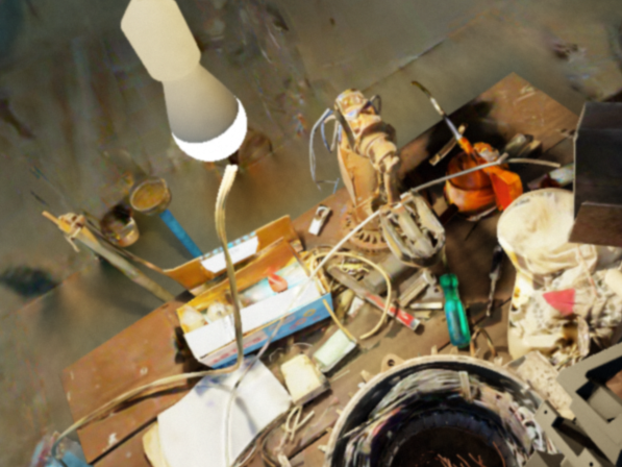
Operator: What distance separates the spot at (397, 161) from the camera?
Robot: 23.0 inches
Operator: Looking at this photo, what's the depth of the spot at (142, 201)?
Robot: 47.0 inches
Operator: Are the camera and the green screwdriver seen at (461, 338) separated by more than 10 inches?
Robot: yes
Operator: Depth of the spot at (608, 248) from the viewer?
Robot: 23.2 inches
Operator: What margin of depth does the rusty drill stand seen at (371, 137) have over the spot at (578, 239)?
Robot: 3.4 inches
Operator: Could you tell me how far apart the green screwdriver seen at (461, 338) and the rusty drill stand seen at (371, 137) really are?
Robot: 11.8 inches
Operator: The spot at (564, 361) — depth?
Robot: 23.3 inches
